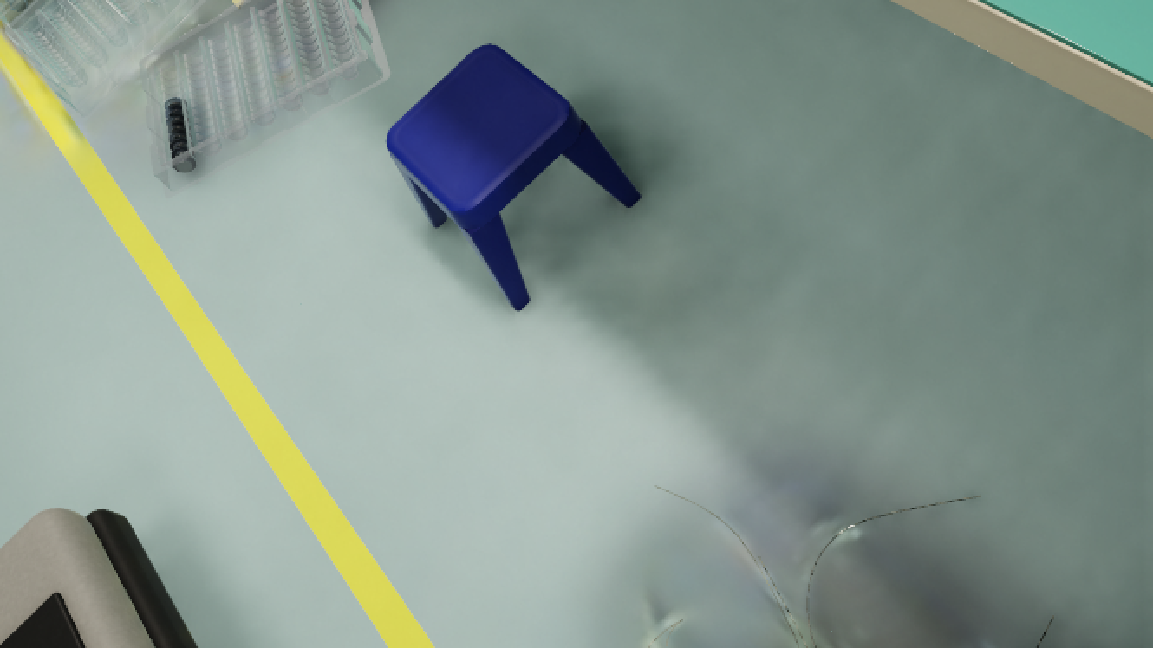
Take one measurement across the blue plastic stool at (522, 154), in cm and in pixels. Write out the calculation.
Physical size ≈ 19.1 cm
Opposite edges: (452, 220), (573, 108)
Size in the image = sqrt((573 - 452)^2 + (220 - 108)^2) = 165 px
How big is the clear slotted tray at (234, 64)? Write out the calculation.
Physical size ≈ 43.2 cm
Opposite edges: (149, 128), (370, 7)
Size in the image = sqrt((370 - 149)^2 + (128 - 7)^2) = 252 px
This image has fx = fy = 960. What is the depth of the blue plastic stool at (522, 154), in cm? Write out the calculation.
Distance from the camera = focal length * physical size / size in the image = 960 * 19.1 / 165 = 111.1 cm
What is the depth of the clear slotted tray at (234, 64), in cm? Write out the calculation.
Distance from the camera = focal length * physical size / size in the image = 960 * 43.2 / 252 = 164.6 cm
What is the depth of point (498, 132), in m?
1.139
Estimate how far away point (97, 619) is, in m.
1.093
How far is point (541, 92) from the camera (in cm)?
113.4
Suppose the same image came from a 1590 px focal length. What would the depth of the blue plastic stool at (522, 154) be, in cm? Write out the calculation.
Distance from the camera = focal length * physical size / size in the image = 1590 * 19.1 / 165 = 184.1 cm
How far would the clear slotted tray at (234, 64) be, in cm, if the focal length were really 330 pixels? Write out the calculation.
Distance from the camera = focal length * physical size / size in the image = 330 * 43.2 / 252 = 56.6 cm
